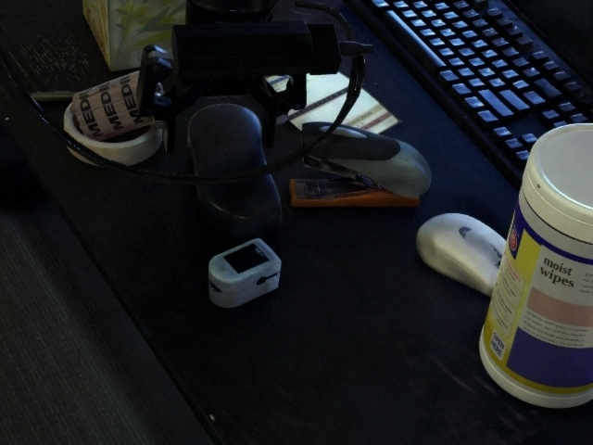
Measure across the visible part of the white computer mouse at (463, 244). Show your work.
Real size ~ 6.0 cm
Edges: (448, 277), (476, 219)
Size in the image = sqrt((476 - 448)**2 + (277 - 219)**2) = 64 px
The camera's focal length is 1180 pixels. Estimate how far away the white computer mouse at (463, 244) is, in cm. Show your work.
Distance = focal length * real size / size in the image = 1180 * 6.0 / 64 = 110.6 cm
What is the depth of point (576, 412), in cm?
94.6
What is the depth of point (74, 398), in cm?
182.2
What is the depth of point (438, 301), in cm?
102.4
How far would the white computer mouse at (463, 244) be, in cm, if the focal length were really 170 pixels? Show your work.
Distance = focal length * real size / size in the image = 170 * 6.0 / 64 = 15.9 cm
